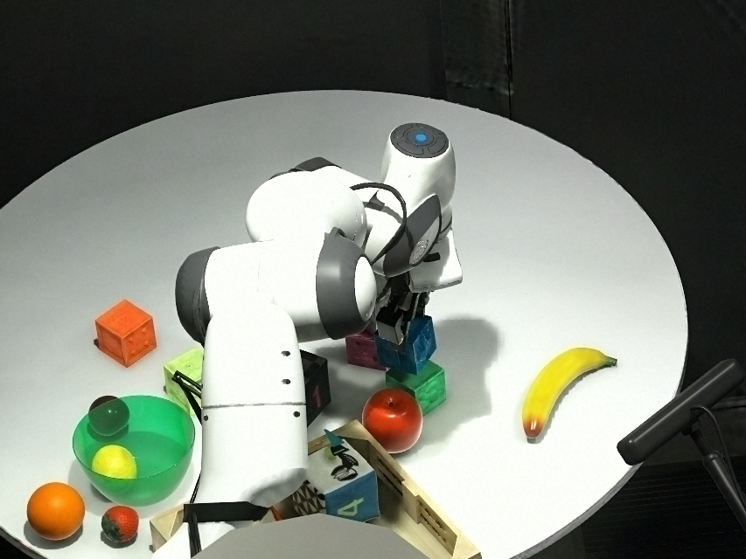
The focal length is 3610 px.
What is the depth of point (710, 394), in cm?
381.4
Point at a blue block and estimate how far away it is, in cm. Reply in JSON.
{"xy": [416, 340], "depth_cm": 447.0}
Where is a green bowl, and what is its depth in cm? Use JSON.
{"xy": [148, 422], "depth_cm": 453.5}
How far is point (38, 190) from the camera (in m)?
4.963
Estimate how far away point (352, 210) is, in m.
3.958
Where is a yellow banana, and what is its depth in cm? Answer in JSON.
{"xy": [587, 357], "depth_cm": 458.7}
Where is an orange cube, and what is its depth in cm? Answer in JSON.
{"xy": [122, 332], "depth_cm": 465.6}
